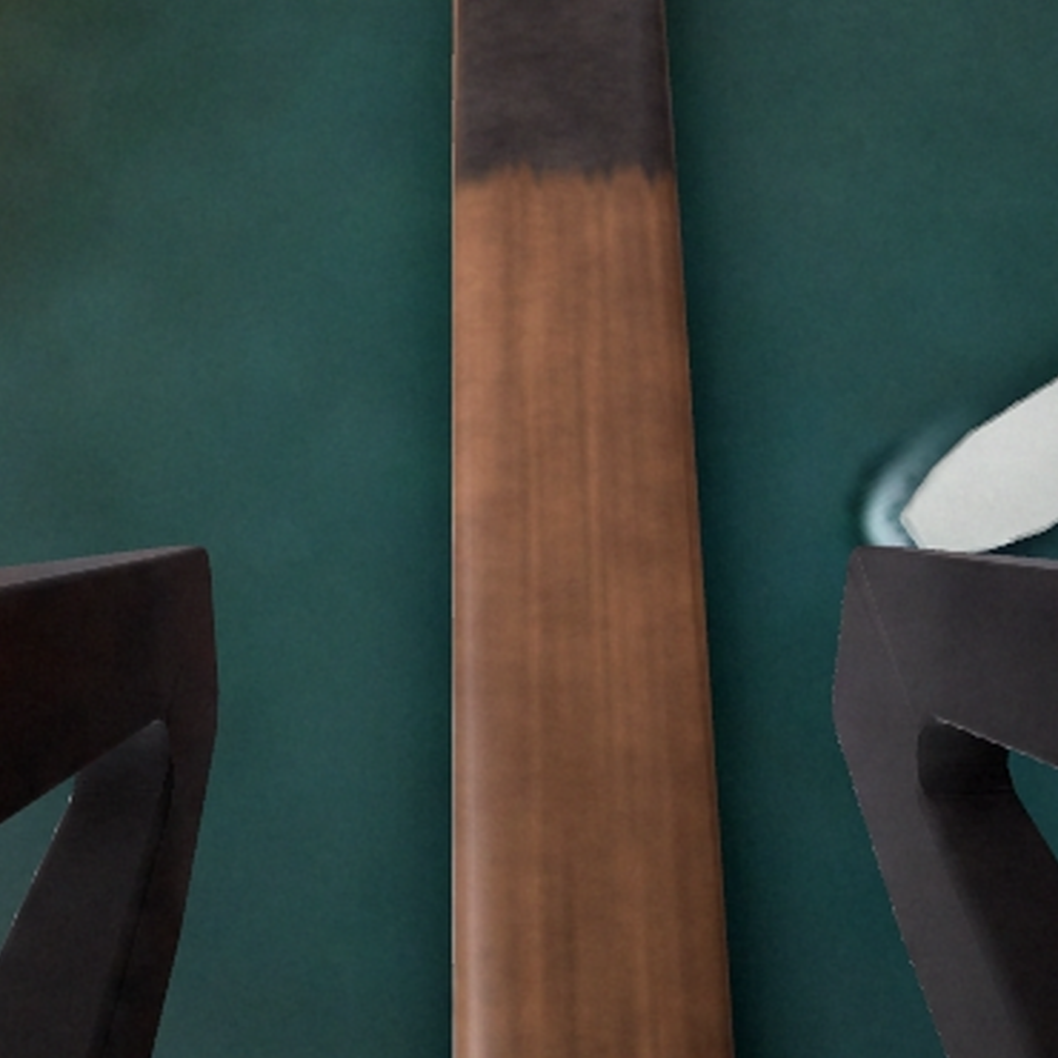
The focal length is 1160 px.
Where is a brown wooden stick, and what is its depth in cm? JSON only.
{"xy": [587, 784], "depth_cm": 11.4}
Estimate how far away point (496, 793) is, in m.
0.11
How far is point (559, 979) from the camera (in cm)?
10.8
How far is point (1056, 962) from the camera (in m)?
0.06
